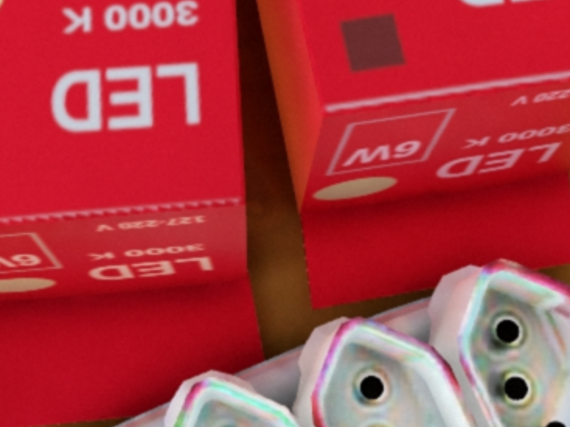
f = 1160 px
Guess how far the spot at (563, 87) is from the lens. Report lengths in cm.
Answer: About 19.0 centimetres.
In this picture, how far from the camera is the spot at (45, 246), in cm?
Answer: Close to 19.1 centimetres.
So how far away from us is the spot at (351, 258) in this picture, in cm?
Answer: Looks like 23.2 centimetres.
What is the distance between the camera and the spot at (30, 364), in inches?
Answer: Looks like 8.8 inches.
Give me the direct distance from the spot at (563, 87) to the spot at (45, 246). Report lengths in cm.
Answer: About 8.9 centimetres.
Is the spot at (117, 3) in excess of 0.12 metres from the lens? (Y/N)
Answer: Y
